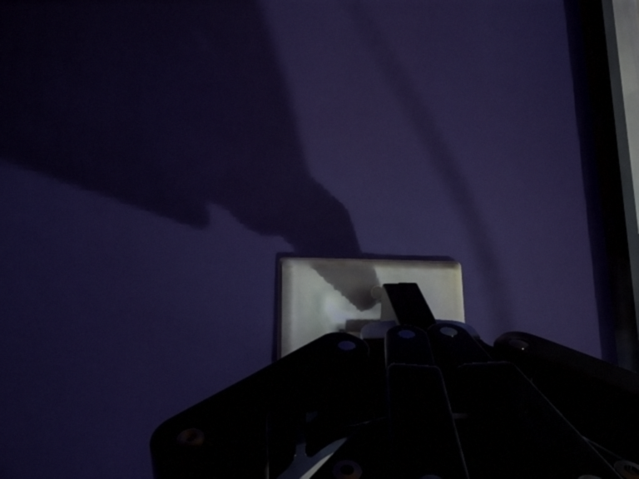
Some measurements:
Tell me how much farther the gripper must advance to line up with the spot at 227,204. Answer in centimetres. 2
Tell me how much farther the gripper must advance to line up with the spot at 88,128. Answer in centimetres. 2
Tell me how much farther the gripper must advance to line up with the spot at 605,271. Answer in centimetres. 4
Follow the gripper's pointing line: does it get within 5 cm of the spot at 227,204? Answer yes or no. no
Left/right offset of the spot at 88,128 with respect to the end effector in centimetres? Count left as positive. 12
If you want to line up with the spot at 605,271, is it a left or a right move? right
